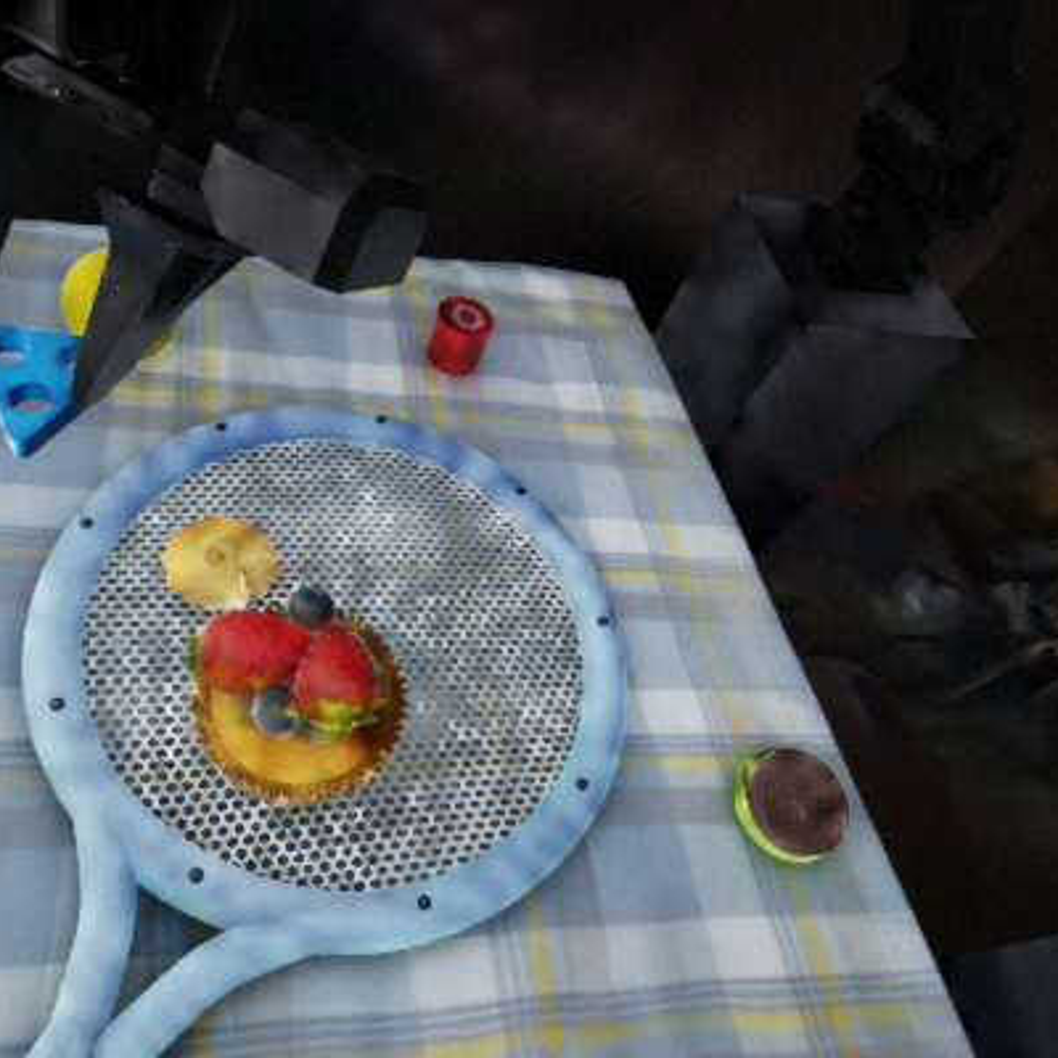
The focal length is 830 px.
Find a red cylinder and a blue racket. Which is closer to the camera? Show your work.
Red cylinder: pixel (450, 329), depth ≈ 40.9 cm
Blue racket: pixel (120, 855), depth ≈ 25.4 cm
Compare the depths: 25.4 < 40.9
Closer to the camera: blue racket
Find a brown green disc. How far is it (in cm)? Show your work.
Location: (784, 789)
Edge pixels: (797, 749), (797, 856)
Size in the image = 856 − 749 = 107 px
True size ≈ 4.3 cm
Distance = focal length × true size ÷ size in the image = 830 × 4.3 ÷ 107 = 33.4 cm
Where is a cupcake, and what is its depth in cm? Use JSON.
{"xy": [297, 696], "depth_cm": 23.8}
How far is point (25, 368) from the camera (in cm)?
25.4
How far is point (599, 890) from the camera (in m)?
0.300
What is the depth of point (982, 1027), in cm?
41.6
